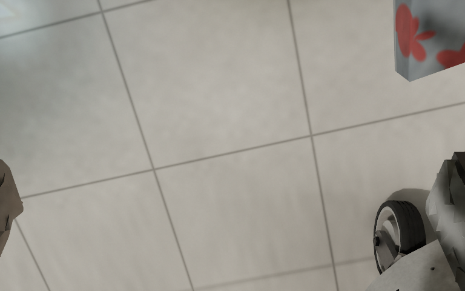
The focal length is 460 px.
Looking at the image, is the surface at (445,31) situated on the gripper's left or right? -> Right
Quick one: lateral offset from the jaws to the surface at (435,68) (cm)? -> 17.6 centimeters right
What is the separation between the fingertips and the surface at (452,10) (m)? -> 0.345 meters
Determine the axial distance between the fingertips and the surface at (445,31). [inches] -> 11.1 inches
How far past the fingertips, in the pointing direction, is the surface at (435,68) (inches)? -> 10.9 inches
